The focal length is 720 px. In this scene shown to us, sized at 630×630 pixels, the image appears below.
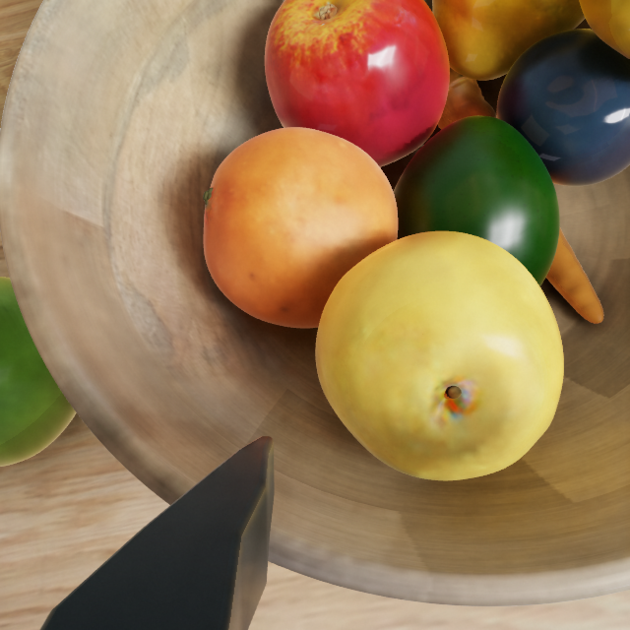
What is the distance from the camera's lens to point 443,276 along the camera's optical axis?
198mm

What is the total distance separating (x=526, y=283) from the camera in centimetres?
20.6

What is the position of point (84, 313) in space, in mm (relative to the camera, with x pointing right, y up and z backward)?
(-76, 0, -238)

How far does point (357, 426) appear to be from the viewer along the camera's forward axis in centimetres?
21.1

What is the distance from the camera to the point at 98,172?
0.910 feet

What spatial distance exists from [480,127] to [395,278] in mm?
97

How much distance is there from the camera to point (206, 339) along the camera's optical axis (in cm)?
27.4

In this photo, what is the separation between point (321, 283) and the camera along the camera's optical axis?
249 mm

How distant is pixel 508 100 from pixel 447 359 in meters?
0.143

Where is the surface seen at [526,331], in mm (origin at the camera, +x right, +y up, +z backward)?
(57, -4, -194)

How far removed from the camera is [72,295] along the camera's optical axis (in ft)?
0.785

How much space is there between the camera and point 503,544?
0.200m

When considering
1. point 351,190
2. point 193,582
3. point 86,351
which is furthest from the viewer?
point 351,190

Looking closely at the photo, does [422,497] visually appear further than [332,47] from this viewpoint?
No

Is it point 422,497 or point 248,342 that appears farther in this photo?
point 248,342

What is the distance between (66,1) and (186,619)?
25.1cm

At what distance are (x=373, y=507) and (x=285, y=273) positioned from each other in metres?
0.082
